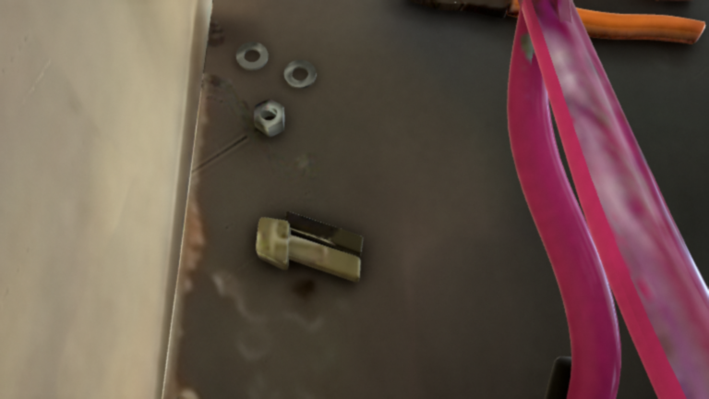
<question>quick q: the loose silver washer at <311, 76> under 100 cm from the cam?</question>
<answer>Yes.</answer>
<question>How far off is point <566, 54> from whoever took this picture? No need to be exact.</question>
<answer>Point <566, 54> sits about 20 cm away.</answer>
<question>Point <573, 112> vs the loose silver nut at <270, 106>: is the first one farther from the camera?</question>
<answer>No.</answer>
<question>I'm trying to tell which is farther from the camera, point <688, 27> or point <690, 351>.</question>
<answer>Point <688, 27> lies farther out.</answer>
<question>distance the loose silver nut at <270, 106> and point <573, 112>
No need to be exact.</question>
<answer>~31 cm</answer>
<question>i need the depth for the orange handled pliers at <594, 26>
No need to be exact.</question>
<answer>50 cm from the camera.</answer>
<question>Seen from the camera, which is farther off, point <557, 195> or point <606, 192>?</question>
<answer>Probably point <557, 195>.</answer>
